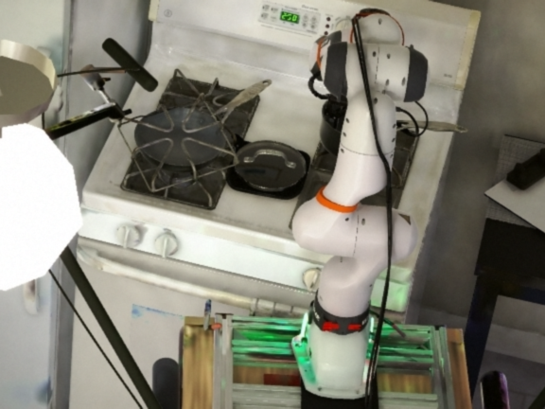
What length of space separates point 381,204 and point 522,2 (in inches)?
25.21

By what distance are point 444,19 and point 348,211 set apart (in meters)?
0.827

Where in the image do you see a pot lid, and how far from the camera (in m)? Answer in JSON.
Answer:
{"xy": [284, 171], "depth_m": 4.758}

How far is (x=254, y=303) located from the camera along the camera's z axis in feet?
15.221

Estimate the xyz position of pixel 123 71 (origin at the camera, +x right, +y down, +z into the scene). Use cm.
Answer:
(-30.8, -27.4, 431.6)

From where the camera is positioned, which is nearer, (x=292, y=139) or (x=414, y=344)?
(x=414, y=344)

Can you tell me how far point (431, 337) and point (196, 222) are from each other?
580 mm

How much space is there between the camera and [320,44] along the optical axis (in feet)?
14.794

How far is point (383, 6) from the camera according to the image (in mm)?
4850

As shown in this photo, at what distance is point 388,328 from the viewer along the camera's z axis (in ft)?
14.899

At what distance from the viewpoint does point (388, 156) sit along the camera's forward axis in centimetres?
414.9

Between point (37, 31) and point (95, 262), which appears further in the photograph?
point (95, 262)

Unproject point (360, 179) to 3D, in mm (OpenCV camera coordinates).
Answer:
(174, -50, 4150)

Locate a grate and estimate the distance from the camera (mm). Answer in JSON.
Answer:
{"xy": [123, 185], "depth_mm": 4695}

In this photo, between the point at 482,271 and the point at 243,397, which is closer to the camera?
the point at 243,397

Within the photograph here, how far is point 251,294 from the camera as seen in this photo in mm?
4703

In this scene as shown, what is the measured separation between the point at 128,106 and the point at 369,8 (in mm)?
650

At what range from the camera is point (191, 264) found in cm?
469.2

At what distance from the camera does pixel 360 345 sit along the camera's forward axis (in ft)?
14.304

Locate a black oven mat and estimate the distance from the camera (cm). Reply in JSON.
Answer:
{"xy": [237, 186], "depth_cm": 473.2}
